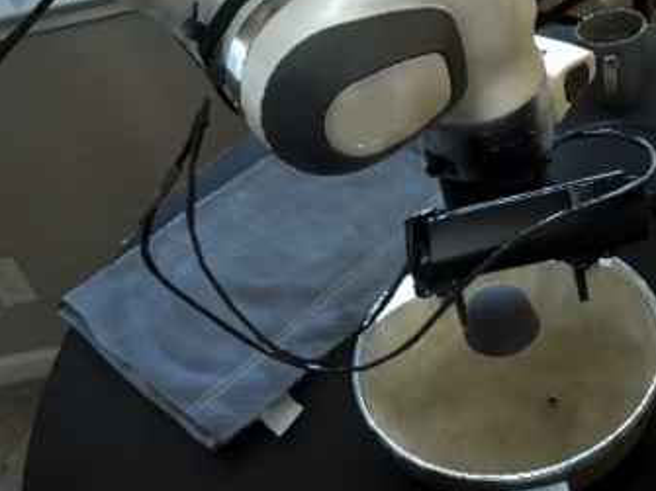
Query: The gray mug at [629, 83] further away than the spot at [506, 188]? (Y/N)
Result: Y
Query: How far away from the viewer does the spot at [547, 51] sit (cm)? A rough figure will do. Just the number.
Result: 53
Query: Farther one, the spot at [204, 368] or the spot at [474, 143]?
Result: spot at [204, 368]
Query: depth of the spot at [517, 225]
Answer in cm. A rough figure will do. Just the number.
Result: 47
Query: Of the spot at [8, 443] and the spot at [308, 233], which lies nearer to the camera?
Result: spot at [308, 233]
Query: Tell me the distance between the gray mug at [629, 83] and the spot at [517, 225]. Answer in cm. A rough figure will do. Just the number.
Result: 62
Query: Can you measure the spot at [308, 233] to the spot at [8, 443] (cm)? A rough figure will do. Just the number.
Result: 127
